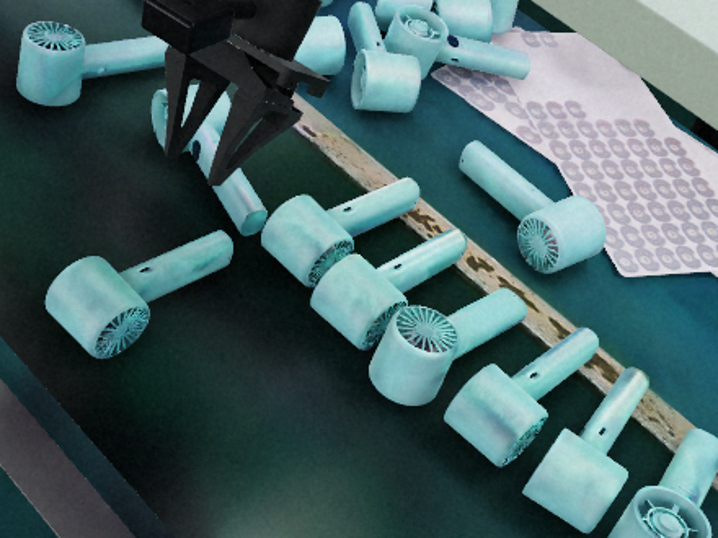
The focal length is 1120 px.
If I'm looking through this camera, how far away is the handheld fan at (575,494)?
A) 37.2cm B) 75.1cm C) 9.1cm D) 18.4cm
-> B
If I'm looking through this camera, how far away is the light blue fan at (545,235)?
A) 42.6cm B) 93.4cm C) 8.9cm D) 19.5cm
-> B
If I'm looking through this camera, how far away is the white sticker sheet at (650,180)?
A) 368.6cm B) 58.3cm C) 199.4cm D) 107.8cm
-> D
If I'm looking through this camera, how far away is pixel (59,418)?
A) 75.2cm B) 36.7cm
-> A
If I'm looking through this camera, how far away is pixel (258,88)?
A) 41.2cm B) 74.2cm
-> B
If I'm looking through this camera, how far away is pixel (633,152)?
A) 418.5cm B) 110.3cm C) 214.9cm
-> B
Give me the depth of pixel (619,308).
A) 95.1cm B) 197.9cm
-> A
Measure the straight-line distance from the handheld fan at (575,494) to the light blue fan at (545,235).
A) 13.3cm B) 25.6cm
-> B
